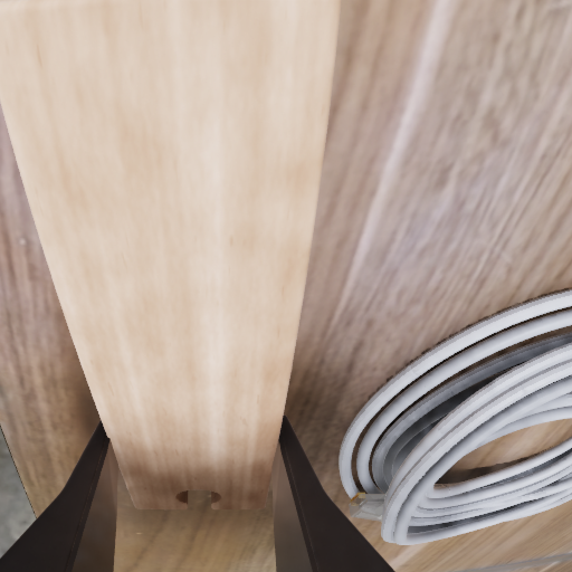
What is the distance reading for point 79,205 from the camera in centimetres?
7.3

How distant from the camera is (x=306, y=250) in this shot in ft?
0.275

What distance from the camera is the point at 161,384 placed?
0.357ft

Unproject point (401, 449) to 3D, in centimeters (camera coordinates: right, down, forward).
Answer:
(4.6, 6.4, 22.4)

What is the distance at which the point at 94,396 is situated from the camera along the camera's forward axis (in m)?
0.111

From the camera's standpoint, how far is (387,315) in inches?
6.72

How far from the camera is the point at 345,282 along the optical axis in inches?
6.25

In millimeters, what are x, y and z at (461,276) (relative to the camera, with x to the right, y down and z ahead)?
(50, -2, 162)

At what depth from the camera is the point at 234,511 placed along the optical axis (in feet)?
0.880

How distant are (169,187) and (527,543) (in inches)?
15.92

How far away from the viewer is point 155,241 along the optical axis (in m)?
0.080

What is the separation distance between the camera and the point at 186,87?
62mm

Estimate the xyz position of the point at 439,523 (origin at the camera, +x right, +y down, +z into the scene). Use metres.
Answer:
(0.073, 0.109, 0.253)

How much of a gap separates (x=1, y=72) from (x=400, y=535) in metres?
0.207

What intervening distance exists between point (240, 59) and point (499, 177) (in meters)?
0.096
